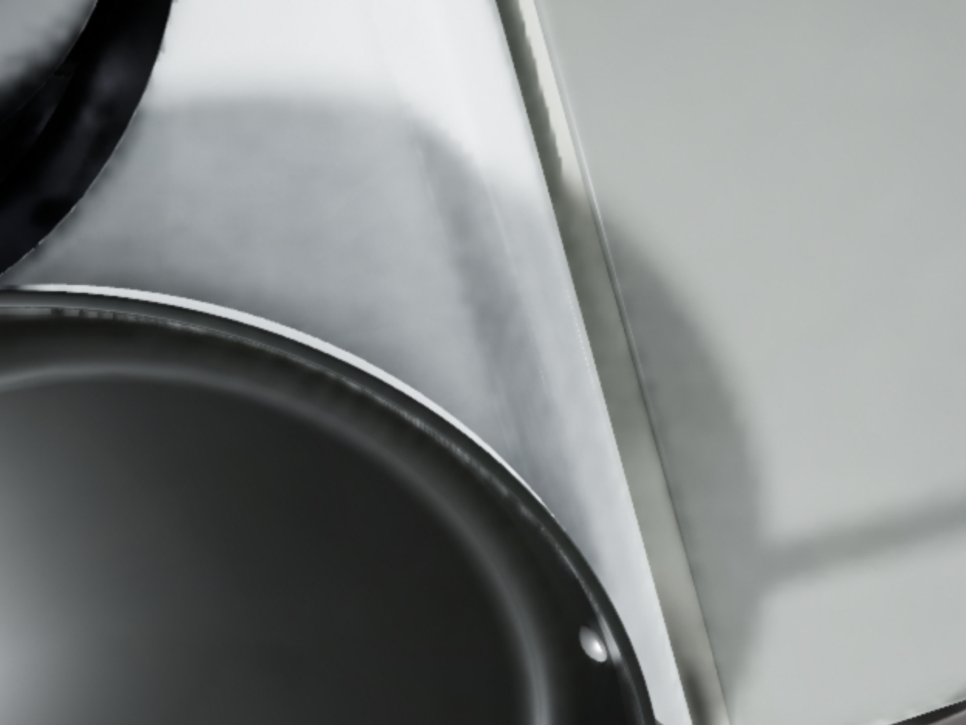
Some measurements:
- Vertically, in the tool's frame, how far is it from the tool tip's line to the point at (140, 147)? Measure in cm. Round it.
= 5 up
- Say how the jaws should travel, in their own frame, to arrive at the point at (229, 326). Measure in cm. Round it.
= 5 left, 2 up and 10 forward
- Where is the point at (140, 147) left-right relative to the gripper fingers, and how far? Measure in cm. Round it.
= 8 left
- How far is the point at (140, 147) in front of your fingers, counting only the direction they point? Measure in cm. Round it.
= 16
